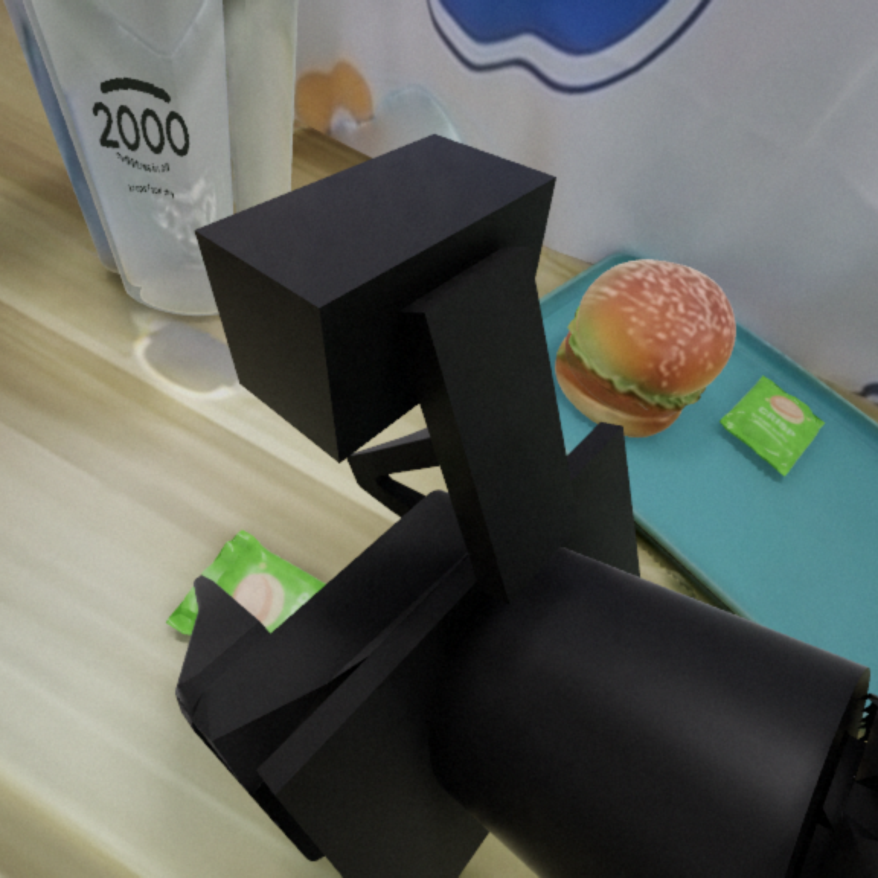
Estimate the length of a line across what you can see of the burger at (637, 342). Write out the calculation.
True span ≈ 8.7 cm
Endpoints: (576, 311), (713, 380)
Span in pixels = √((713 - 576)² + (380 - 311)²) = 153 px
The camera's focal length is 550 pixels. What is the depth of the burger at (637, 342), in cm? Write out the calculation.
Depth = focal length · true span / span in pixels = 550 · 8.7 / 153 = 31.3 cm
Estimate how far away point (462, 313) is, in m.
0.064
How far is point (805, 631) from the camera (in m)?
0.298
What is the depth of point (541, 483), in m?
0.083
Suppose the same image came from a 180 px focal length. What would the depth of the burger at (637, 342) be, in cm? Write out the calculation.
Depth = focal length · true span / span in pixels = 180 · 8.7 / 153 = 10.2 cm
